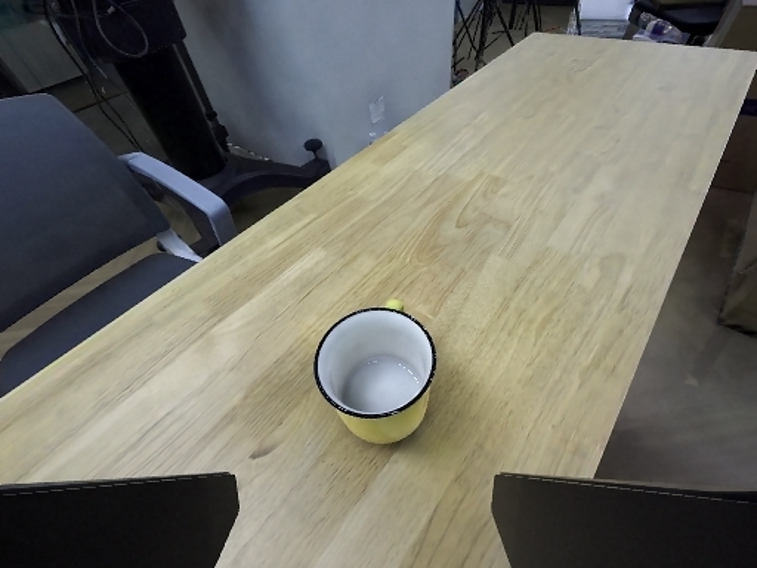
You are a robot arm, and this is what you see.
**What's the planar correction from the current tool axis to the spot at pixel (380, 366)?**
Right by 0.6 cm and down by 9.7 cm

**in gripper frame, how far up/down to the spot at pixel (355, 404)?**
Down by 12.1 cm

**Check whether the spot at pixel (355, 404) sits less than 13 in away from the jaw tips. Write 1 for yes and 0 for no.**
1

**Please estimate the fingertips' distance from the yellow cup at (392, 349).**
Roughly 25.1 cm

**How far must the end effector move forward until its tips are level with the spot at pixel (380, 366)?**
Roughly 24.4 cm

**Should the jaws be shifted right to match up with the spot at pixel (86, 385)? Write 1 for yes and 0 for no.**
0

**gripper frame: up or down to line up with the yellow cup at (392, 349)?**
Down

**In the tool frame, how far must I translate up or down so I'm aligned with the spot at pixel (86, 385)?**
Down by 13.3 cm

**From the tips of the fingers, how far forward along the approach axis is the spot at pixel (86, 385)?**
Roughly 26.6 cm

